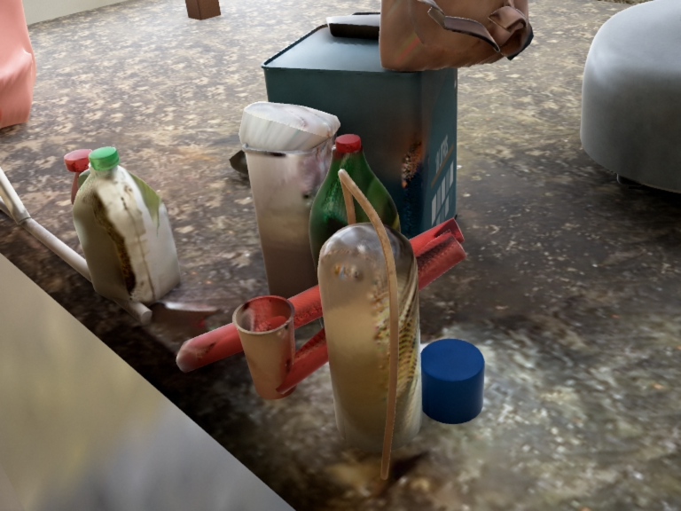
Operator: Which is farther out, the white jug at column 121, row 224 or the white pipes at column 55, row 245? Tell me briefly.
Robot: The white pipes lies farther out.
Operator: The white pipe at column 11, row 194 or pixel column 327, row 53: which one is farther away from the camera? Tell me briefly.
Robot: the white pipe at column 11, row 194
Operator: Could you estimate how far pixel column 64, row 277 is from the camera, in cm? A rough figure will do. Tell me briefly.
Robot: That's 117 cm.
Operator: Depth check: which is nearer the camera, pixel column 181, row 264 or pixel column 442, row 330? Tell me briefly.
Robot: Pixel column 442, row 330, by the look of it.
Operator: how far the white pipes at column 55, row 245 from the white jug at column 121, row 224
In cm, please. A rough figure will do. Tell me briefly.
Robot: I'd say 33 cm.
